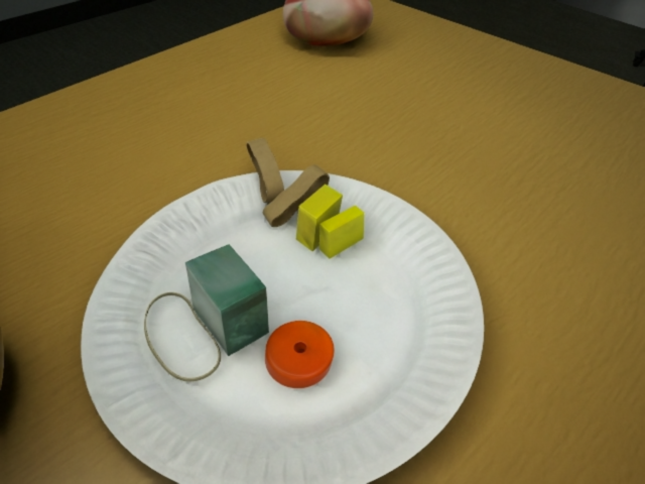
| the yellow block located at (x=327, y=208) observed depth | 31.5 cm |
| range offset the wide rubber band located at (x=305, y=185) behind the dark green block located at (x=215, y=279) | 8.0 cm |
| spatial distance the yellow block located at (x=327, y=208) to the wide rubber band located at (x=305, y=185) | 3.6 cm |
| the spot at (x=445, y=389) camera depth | 24.8 cm |
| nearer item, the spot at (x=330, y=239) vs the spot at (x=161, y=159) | the spot at (x=330, y=239) |
